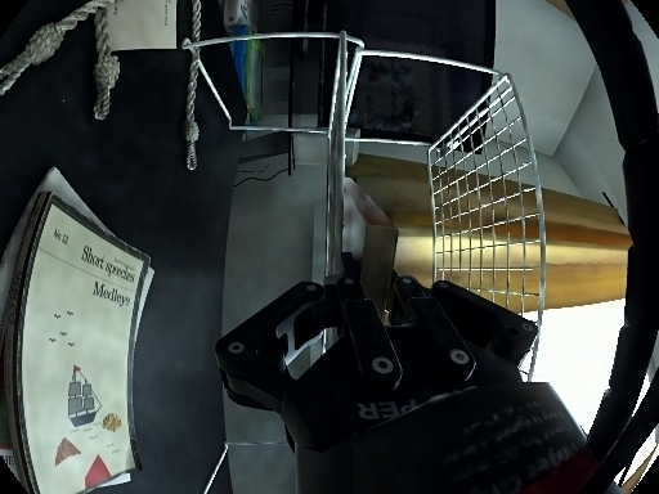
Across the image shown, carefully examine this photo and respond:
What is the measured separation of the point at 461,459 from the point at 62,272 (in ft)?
0.592

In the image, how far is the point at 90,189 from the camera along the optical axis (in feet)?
0.455

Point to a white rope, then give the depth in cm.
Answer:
(106, 70), 11.0 cm

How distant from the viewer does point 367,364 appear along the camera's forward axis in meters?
0.071

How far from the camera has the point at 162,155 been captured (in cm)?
23.8

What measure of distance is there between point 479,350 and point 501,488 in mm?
69

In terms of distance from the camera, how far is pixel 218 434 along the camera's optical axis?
0.367m

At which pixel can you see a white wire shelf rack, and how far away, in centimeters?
(337, 238), 18.3 centimeters

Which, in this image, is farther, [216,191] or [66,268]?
[216,191]

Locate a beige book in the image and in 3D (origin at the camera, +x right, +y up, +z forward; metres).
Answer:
(79, 400), at (-0.149, -0.092, 0.090)

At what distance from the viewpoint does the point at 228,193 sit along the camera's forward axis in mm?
479

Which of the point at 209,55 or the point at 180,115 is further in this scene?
the point at 209,55

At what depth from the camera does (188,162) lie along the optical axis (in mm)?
292

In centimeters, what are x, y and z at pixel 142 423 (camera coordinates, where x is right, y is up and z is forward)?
(-18.3, -17.3, 17.6)

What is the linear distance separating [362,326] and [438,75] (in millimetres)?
970

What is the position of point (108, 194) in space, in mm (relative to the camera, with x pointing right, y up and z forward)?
(-176, 42, 161)

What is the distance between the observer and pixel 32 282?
7.3 cm

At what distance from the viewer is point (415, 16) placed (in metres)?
0.631

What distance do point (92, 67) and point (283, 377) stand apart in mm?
234

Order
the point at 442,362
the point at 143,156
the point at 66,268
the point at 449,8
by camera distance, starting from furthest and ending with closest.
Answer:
the point at 449,8
the point at 143,156
the point at 66,268
the point at 442,362
